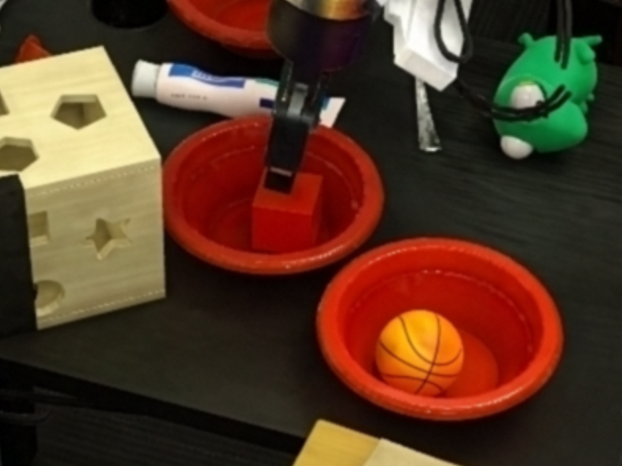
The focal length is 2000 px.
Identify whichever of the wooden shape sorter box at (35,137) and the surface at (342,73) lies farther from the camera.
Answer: The surface at (342,73).
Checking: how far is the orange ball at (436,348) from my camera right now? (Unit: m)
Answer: 1.41 m.
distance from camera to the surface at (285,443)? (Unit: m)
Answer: 1.43 m.
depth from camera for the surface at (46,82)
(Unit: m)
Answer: 1.48 m.
